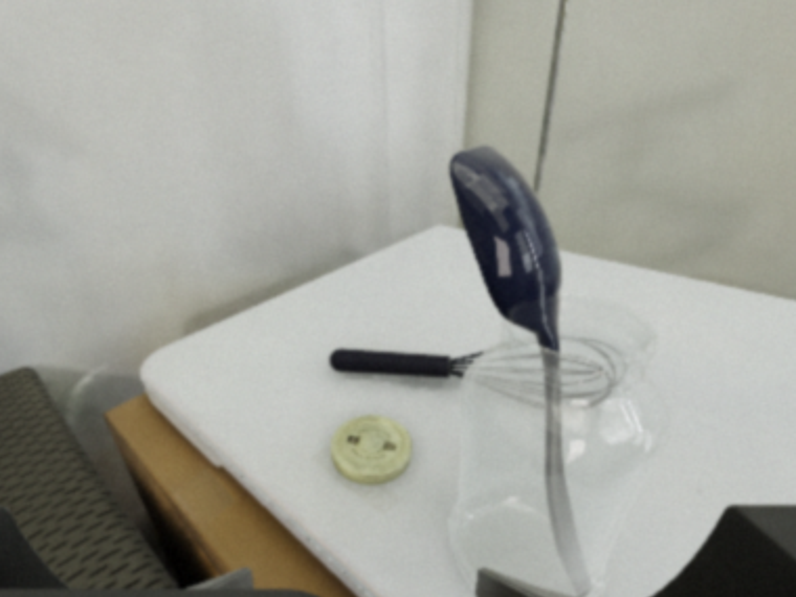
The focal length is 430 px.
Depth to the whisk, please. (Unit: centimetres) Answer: The camera sees the whisk at a depth of 42.5 cm.
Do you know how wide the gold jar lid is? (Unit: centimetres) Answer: A grasp on the gold jar lid requires a jaw opening of about 6.3 cm.
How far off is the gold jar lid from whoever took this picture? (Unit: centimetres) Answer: The camera depth at the gold jar lid is 33.7 cm.
